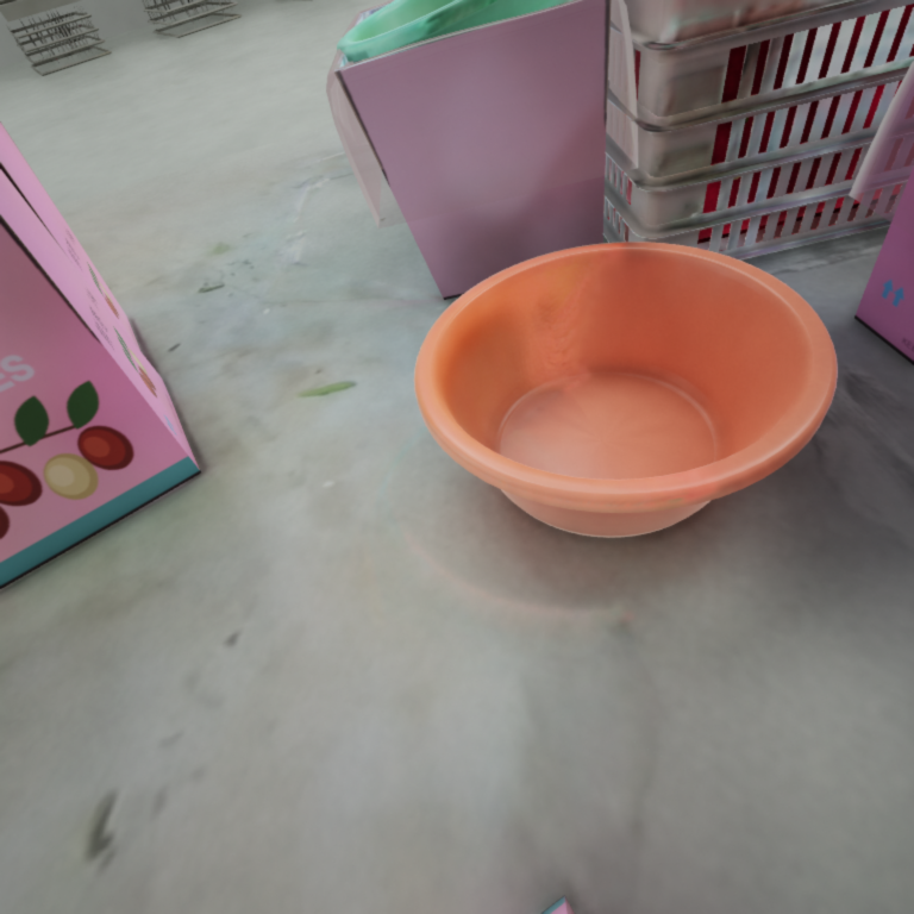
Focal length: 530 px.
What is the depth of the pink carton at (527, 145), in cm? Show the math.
True span: about 28.0 cm
Edges: (357, 181), (635, 123)
Apparent span = sqrt((635 - 357)^2 + (181 - 123)^2) = 284 px
Distance = focal length * true span / apparent span = 530 * 28.0 / 284 = 52.3 cm
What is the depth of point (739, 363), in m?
0.42
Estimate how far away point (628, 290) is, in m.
0.47
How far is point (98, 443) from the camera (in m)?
0.46
